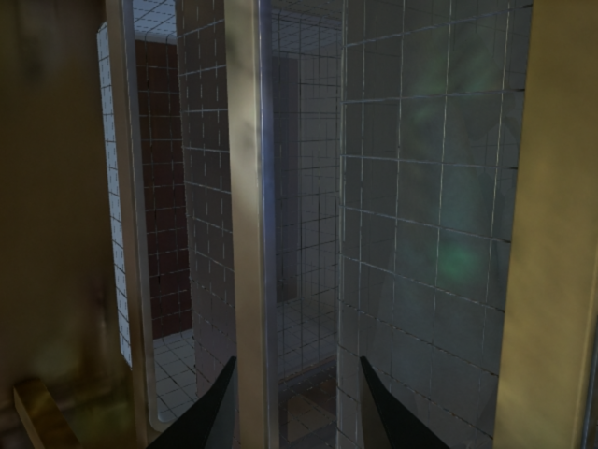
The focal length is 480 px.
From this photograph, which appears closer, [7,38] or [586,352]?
[586,352]

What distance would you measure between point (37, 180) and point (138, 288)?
0.457 meters

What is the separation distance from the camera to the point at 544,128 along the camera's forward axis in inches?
7.39

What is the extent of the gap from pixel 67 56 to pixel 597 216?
91.5 centimetres

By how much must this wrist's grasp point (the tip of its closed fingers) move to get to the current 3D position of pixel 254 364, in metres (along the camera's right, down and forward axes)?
(-0.035, 0.046, 0.164)

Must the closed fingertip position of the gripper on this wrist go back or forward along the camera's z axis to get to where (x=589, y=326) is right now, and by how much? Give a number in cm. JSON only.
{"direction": "back", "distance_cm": 2.9}

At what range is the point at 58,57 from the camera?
0.855 metres

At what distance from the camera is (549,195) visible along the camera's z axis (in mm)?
190

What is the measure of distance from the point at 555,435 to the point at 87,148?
902 millimetres

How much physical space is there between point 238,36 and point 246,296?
19.1 cm

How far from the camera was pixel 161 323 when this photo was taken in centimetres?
76.6

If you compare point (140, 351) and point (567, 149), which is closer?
point (567, 149)

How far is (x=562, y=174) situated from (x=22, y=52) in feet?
2.941

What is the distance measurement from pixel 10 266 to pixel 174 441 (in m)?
0.845

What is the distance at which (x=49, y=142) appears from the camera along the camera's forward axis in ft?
2.841

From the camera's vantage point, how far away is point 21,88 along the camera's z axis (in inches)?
32.48

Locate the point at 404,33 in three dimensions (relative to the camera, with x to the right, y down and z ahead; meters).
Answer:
(0.058, -0.105, 0.264)

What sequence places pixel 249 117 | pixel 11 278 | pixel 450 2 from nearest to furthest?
pixel 450 2 → pixel 249 117 → pixel 11 278

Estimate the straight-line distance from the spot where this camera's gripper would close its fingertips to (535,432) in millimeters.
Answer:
106

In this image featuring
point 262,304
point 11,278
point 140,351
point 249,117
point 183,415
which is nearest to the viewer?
point 183,415

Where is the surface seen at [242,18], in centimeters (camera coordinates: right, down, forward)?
(-3.8, -14.0, 32.7)

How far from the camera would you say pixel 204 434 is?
0.160 meters

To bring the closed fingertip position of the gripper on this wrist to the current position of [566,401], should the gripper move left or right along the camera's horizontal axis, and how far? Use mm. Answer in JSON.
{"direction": "right", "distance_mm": 109}

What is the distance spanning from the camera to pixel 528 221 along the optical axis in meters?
0.198

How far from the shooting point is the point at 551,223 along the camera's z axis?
7.50 inches

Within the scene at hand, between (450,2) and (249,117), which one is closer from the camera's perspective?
(450,2)

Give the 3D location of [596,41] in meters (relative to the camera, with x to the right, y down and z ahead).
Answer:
(0.106, -0.065, 0.170)
